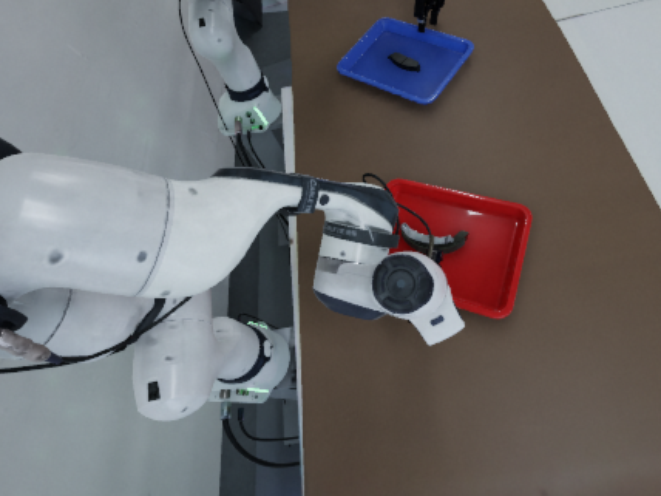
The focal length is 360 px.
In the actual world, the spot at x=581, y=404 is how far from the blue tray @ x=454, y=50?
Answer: Around 37.3 inches
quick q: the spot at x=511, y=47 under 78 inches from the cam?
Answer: Yes
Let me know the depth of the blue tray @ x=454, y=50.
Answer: Around 39.6 inches
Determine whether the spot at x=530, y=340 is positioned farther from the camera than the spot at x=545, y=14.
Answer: No
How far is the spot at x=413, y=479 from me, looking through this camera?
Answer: Around 24.9 inches
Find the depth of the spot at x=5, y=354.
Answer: Around 16.3 inches
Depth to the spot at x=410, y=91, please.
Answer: Around 38.9 inches
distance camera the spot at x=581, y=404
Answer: Around 23.6 inches
